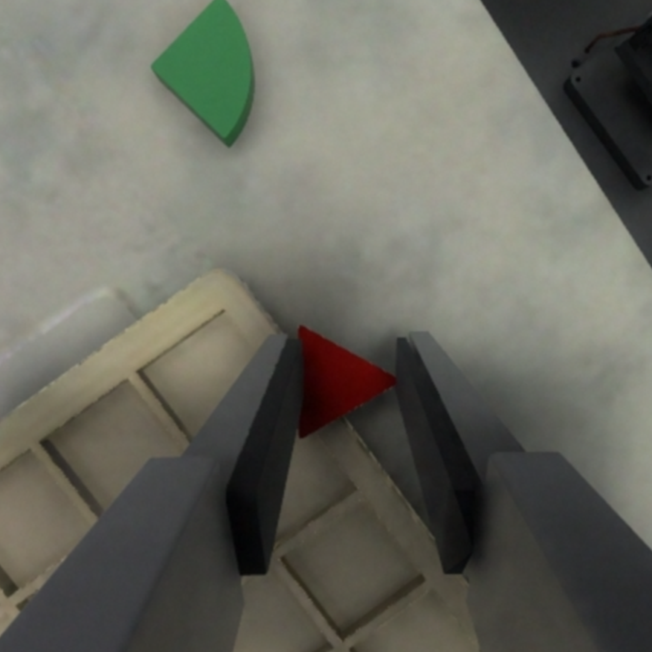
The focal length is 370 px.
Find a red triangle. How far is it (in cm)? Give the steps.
Location: (336, 384)
Edges: (304, 381), (396, 381)
Size in pixels = 396 - 304 = 92 px
Actual size ≈ 2.0 cm
Depth = focal length * actual size / size in pixels = 370 * 2.0 / 92 = 8.0 cm
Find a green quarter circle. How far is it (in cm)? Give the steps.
Location: (225, 87)
Edges: (187, 108), (248, 45)
Size in pixels = sqrt((248 - 187)^2 + (108 - 45)^2) = 88 px
Actual size ≈ 2.1 cm
Depth = focal length * actual size / size in pixels = 370 * 2.1 / 88 = 8.8 cm
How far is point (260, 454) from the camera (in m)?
0.04
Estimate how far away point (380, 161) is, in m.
0.10
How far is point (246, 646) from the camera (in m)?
0.10
